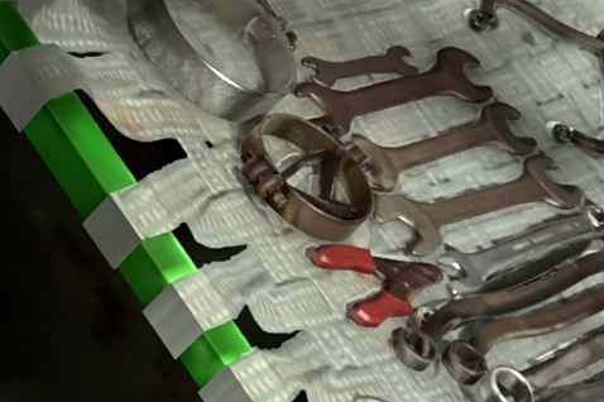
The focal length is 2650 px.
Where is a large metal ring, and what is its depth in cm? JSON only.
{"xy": [228, 1], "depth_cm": 199.5}
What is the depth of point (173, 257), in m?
1.72
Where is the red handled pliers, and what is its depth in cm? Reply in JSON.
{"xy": [340, 257], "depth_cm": 188.7}
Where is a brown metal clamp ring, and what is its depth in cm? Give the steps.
Location: (286, 200)
Edge pixels: (259, 122), (361, 224)
Apparent size = √((361 - 259)² + (224 - 122)²) = 144 px
Real size ≈ 10.4 cm
Depth = focal length · real size / apparent size = 2650 · 10.4 / 144 = 191.4 cm
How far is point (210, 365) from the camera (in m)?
1.70
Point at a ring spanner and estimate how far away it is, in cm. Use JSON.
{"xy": [593, 304], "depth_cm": 205.0}
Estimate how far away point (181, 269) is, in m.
1.72
